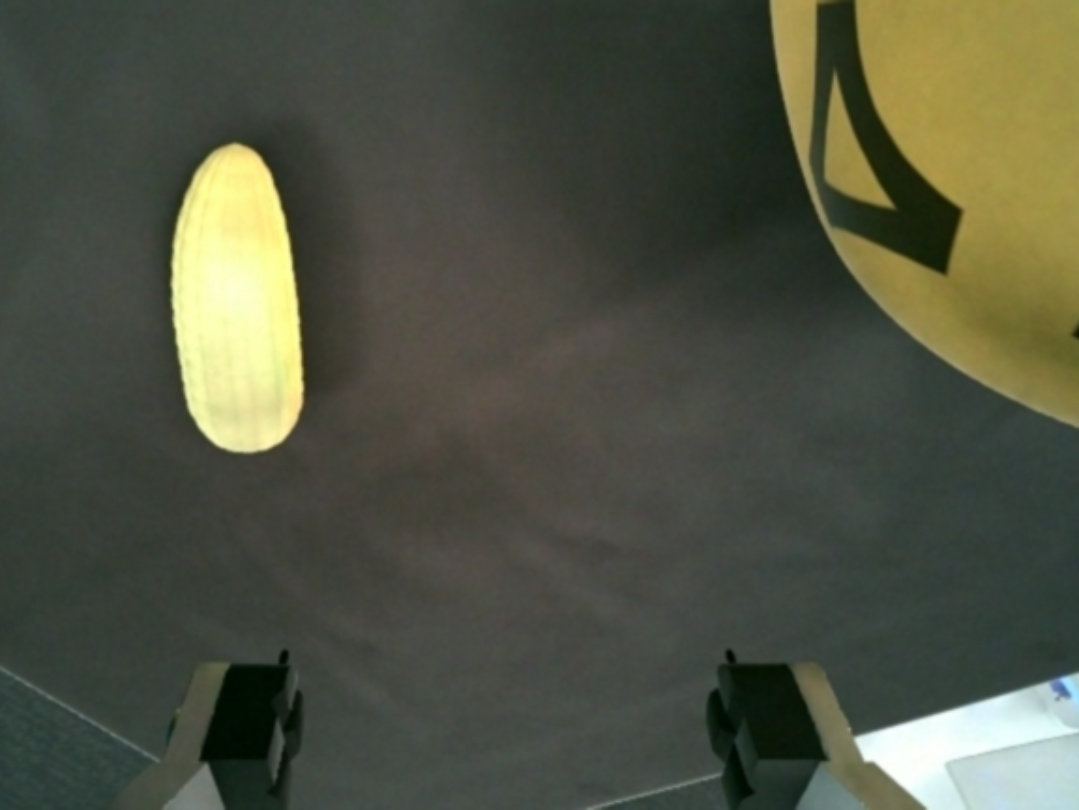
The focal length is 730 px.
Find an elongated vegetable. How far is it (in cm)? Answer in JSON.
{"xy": [244, 323], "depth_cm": 18.5}
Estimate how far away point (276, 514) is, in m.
0.27
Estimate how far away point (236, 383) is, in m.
0.19
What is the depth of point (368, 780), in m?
0.38
